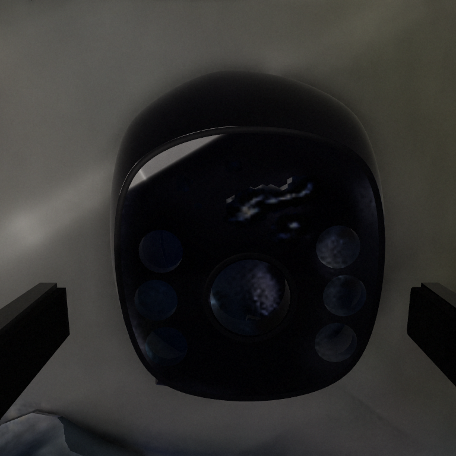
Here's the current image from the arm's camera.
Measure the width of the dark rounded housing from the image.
6.9 cm.
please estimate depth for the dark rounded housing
10.4 cm.
